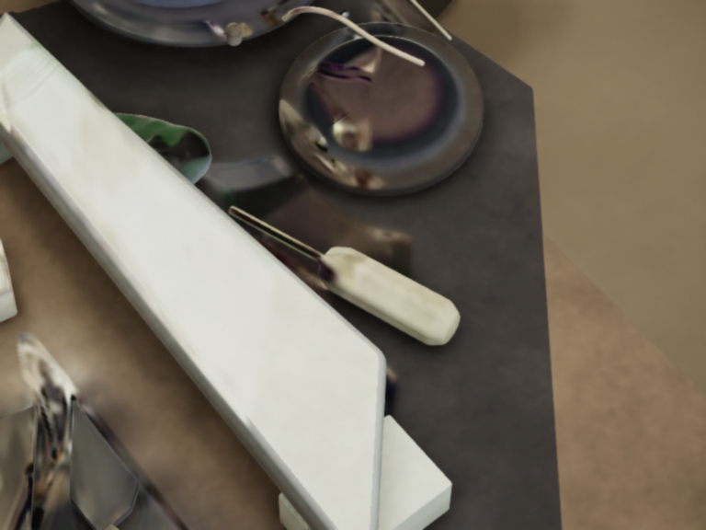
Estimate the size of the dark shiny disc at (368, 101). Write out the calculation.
True span ≈ 11.6 cm
Edge pixels: (279, 98), (483, 107)
Span in the image = √((483 − 279)² + (107 − 98)²) = 204 px
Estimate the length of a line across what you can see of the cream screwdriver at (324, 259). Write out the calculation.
True span ≈ 14.5 cm
Edge pixels: (229, 207), (455, 331)
Span in the image = √((455 − 229)² + (331 − 207)²) = 258 px
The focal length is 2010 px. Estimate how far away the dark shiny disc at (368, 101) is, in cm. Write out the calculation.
Distance from the camera = focal length × true span / span in the image = 2010 × 11.6 / 204 = 114.3 cm
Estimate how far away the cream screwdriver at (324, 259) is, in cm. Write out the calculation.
Distance from the camera = focal length × true span / span in the image = 2010 × 14.5 / 258 = 113.0 cm
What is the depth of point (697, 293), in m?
1.942
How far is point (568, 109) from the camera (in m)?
2.053
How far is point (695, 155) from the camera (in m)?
2.024
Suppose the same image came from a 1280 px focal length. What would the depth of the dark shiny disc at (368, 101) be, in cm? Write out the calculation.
Distance from the camera = focal length × true span / span in the image = 1280 × 11.6 / 204 = 72.8 cm
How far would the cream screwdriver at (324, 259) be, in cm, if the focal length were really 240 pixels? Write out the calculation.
Distance from the camera = focal length × true span / span in the image = 240 × 14.5 / 258 = 13.5 cm
